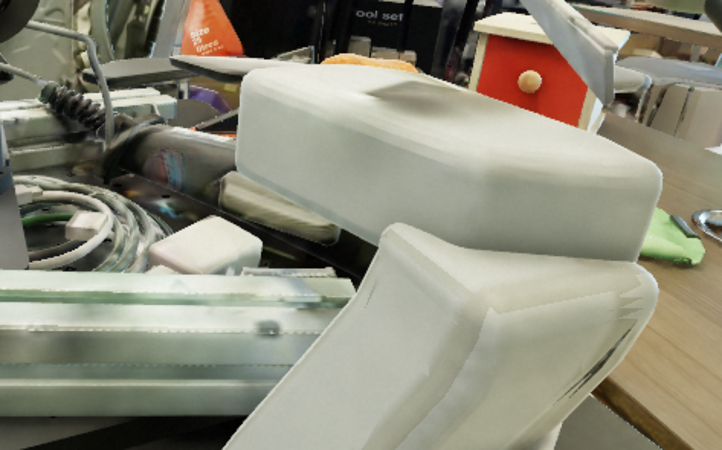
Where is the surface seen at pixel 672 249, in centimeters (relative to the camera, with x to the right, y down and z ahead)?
(20.9, 1.6, 47.9)

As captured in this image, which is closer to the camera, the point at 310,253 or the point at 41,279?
the point at 41,279

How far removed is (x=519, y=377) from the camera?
131mm

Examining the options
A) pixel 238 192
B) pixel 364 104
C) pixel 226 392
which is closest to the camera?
pixel 364 104

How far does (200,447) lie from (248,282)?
0.06 metres

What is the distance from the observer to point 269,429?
176 mm

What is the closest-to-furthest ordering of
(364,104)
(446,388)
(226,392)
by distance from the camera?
(446,388), (364,104), (226,392)

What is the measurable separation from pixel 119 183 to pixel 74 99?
0.205ft

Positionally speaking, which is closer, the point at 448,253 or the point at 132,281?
the point at 448,253

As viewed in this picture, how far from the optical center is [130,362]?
22.3 centimetres

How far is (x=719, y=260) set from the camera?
19.84 inches

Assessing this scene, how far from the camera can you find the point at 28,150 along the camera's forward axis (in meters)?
0.41

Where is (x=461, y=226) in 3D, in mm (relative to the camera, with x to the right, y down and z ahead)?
(20, 0, 136)

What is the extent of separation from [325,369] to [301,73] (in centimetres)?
7.7

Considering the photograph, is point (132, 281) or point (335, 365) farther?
point (132, 281)

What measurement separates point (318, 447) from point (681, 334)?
0.994 feet

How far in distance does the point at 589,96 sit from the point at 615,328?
63.9 centimetres

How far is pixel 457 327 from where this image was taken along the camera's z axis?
0.416 feet

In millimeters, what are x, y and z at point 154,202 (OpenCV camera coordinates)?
(-132, -14, 405)

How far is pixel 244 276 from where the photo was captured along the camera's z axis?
0.26m

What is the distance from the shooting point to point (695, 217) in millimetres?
567

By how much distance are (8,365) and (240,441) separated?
101 mm

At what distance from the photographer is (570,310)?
5.04 inches
